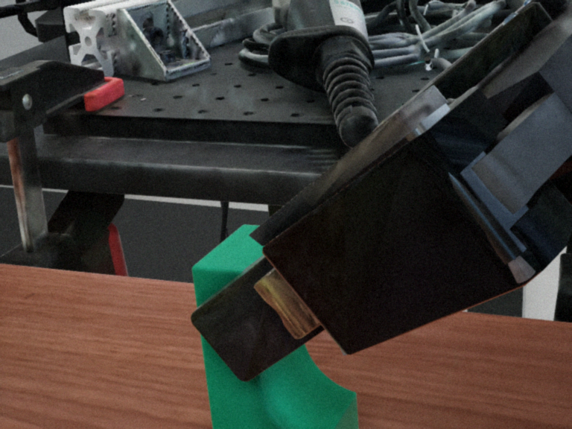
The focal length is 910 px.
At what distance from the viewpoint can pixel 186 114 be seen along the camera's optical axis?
1.531ft

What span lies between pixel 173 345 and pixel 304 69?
20.0 cm

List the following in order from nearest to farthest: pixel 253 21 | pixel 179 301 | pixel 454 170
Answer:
pixel 454 170
pixel 179 301
pixel 253 21

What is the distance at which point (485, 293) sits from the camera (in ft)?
0.447

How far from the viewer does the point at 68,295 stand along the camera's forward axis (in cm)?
36.2

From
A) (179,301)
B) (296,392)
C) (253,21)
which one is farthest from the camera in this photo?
(253,21)

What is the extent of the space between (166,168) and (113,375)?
146 mm

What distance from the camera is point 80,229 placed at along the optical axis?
1.575ft

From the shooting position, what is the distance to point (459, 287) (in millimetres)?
140

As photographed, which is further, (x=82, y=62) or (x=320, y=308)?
(x=82, y=62)

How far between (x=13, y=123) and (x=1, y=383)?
15.5 cm

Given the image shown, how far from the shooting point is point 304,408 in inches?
9.29

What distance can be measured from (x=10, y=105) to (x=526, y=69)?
1.033 feet

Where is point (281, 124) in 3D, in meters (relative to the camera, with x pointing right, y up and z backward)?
(-0.002, 0.044, -0.444)

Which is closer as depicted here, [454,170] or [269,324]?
[454,170]

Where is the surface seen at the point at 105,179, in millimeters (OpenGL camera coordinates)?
(-88, 17, -444)

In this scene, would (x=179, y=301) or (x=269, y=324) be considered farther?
(x=179, y=301)

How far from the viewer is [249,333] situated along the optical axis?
21.2 cm

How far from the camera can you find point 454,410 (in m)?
0.276

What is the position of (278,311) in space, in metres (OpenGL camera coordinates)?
(-0.002, -0.021, -0.193)

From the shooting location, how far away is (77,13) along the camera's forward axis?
54.8 cm

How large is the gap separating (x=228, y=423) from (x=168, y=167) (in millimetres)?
215

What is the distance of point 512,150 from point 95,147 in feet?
1.153
